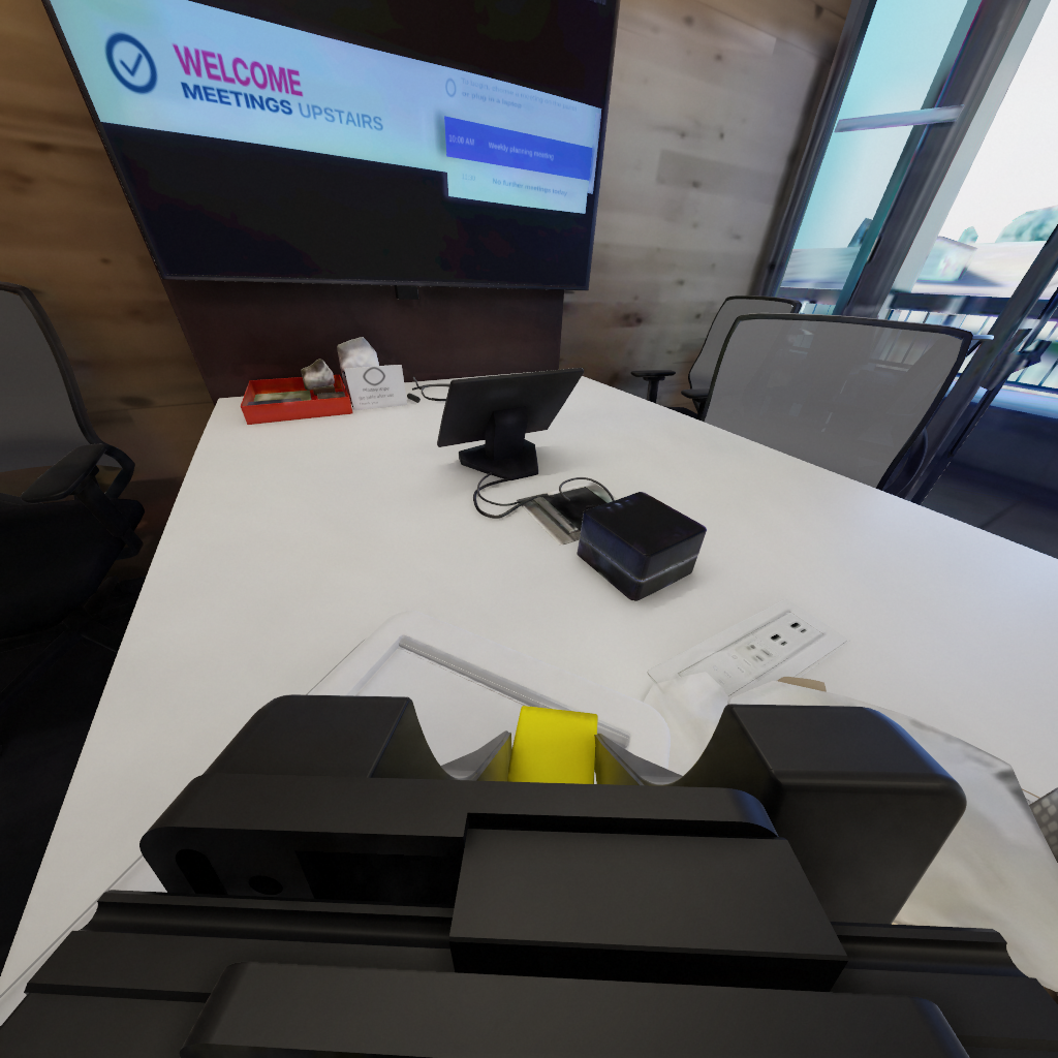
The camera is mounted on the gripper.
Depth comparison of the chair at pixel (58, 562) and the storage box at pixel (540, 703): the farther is the chair.
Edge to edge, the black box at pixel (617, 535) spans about one hundred fifty-nine millimetres.
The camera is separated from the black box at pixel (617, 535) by four hundred sixty-three millimetres.
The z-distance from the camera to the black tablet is seven hundred millimetres.
